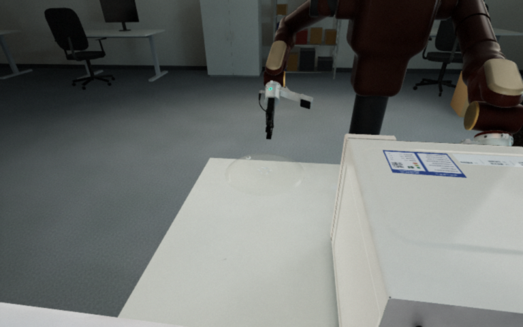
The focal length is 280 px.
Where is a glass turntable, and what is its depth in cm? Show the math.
Location: (266, 169)
Opposite edges: (224, 174), (304, 174)
Size in pixels = 304 - 224 = 80 px
Actual size ≈ 23.9 cm
Distance from the camera = focal length * actual size / size in pixels = 280 * 23.9 / 80 = 83.7 cm
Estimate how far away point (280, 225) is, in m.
0.67
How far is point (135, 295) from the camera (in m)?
0.52
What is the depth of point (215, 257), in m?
0.59
